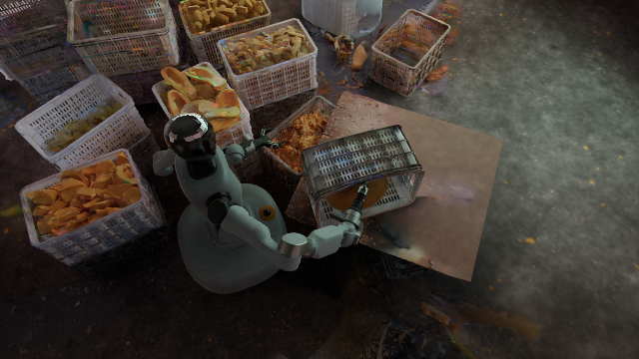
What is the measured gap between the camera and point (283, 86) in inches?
99.29

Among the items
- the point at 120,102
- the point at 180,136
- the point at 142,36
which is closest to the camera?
the point at 180,136

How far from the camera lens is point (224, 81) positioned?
87.16 inches

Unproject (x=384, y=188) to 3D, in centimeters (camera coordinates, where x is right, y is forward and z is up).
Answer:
(33.0, 208.7, -4.8)

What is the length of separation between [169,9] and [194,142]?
1.459 meters

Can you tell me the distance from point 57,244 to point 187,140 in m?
1.003

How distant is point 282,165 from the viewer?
2.417 m

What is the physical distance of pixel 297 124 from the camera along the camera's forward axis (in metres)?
2.537

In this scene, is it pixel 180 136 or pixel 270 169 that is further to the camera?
pixel 270 169

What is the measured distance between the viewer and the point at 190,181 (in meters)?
1.623

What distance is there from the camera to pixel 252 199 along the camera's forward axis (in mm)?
2277

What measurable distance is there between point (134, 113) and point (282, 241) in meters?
1.404

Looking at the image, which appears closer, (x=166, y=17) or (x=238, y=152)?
(x=238, y=152)

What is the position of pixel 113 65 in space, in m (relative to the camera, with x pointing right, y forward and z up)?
(-1.209, 2.424, 0.670)

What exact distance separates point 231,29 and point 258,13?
0.221 metres

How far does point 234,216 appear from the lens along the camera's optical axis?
5.122 ft

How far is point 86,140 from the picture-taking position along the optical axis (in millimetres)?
2163
